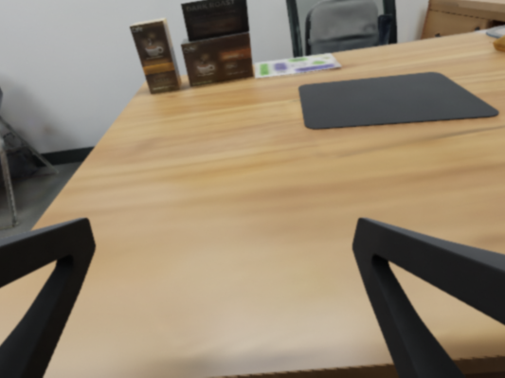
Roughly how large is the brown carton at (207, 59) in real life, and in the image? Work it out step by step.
True span ≈ 15.5 cm
Endpoints: (184, 63), (250, 53)
Apparent span = sqrt((250 - 184)^2 + (63 - 53)^2) = 67 px
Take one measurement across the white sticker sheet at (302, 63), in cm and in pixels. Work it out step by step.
True span ≈ 19.8 cm
Endpoints: (255, 70), (336, 59)
Apparent span = sqrt((336 - 255)^2 + (70 - 59)^2) = 82 px
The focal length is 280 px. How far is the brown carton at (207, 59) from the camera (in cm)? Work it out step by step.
Distance = focal length * true span / apparent span = 280 * 15.5 / 67 = 64.8 cm
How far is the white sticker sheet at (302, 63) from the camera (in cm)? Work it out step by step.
Distance = focal length * true span / apparent span = 280 * 19.8 / 82 = 67.6 cm
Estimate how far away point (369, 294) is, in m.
0.097
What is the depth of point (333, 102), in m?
0.494
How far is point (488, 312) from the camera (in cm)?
5.4
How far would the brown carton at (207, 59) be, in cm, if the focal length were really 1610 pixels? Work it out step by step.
Distance = focal length * true span / apparent span = 1610 * 15.5 / 67 = 372.5 cm
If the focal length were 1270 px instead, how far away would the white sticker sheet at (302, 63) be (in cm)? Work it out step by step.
Distance = focal length * true span / apparent span = 1270 * 19.8 / 82 = 306.7 cm
